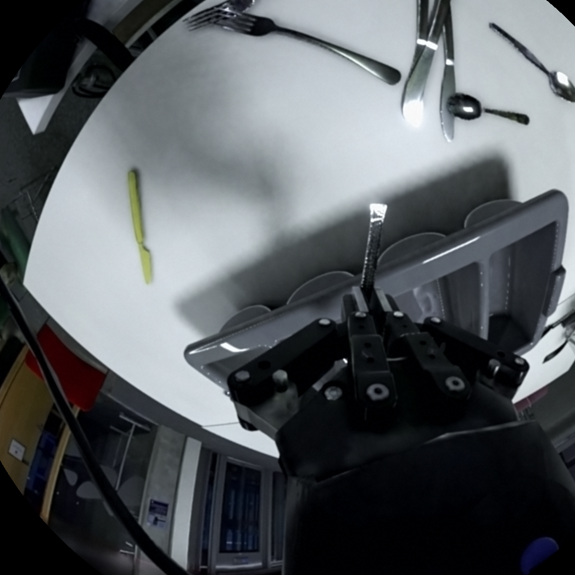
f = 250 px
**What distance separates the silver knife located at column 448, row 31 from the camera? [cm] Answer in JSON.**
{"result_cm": 14.4}

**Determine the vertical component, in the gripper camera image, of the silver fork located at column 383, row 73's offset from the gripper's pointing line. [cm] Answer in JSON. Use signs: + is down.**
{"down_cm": -20.2}

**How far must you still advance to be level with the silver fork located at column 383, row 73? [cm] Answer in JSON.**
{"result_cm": 10.1}

